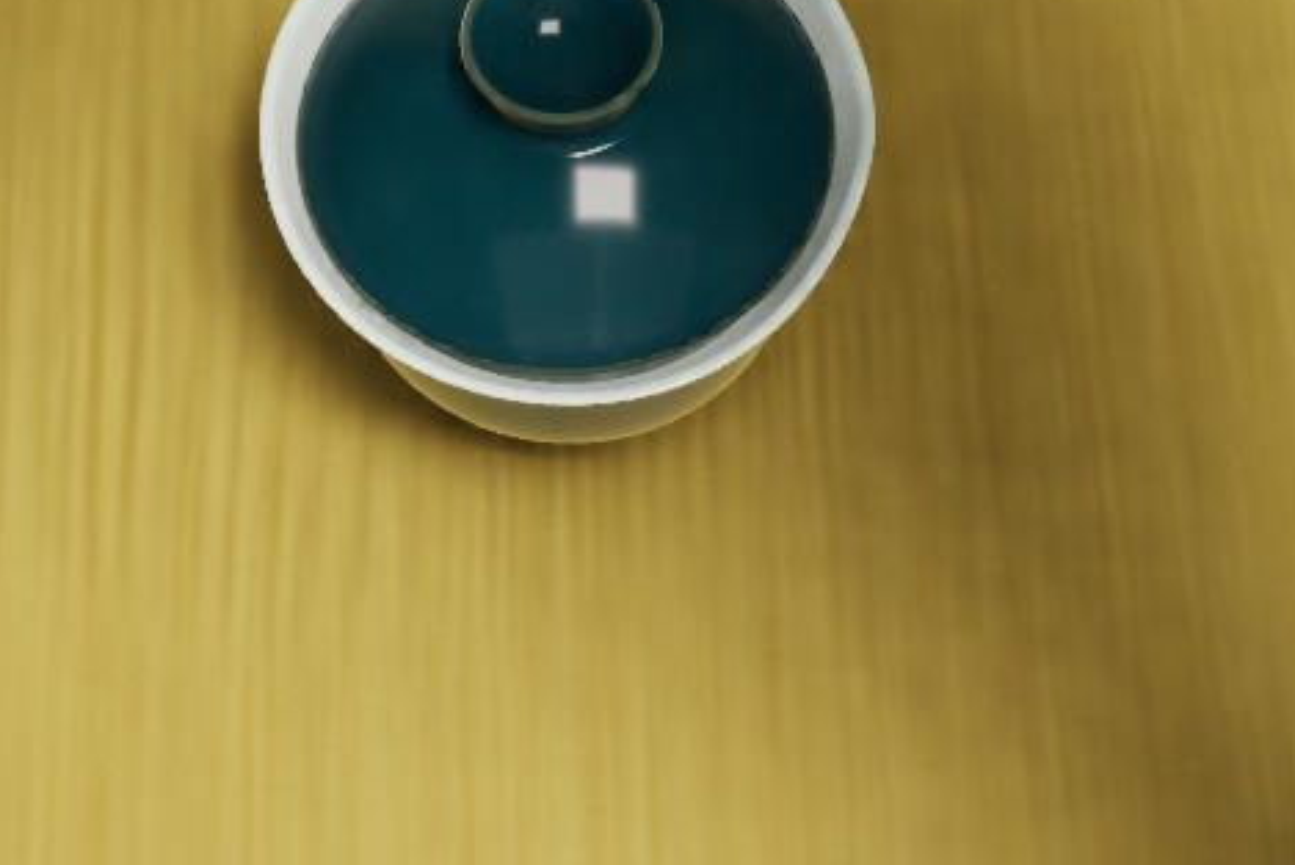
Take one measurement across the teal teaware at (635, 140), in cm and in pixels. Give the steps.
Actual size ≈ 7.4 cm
Endpoints: (296, 140), (836, 140)
Size in pixels = 836 - 296 = 540 px
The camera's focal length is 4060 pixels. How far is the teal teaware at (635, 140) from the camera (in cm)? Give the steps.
Depth = focal length * actual size / size in pixels = 4060 * 7.4 / 540 = 55.6 cm
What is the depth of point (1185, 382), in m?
0.594
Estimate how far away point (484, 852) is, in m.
0.554
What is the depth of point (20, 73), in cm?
61.5
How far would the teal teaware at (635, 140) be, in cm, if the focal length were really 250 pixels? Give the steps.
Depth = focal length * actual size / size in pixels = 250 * 7.4 / 540 = 3.4 cm
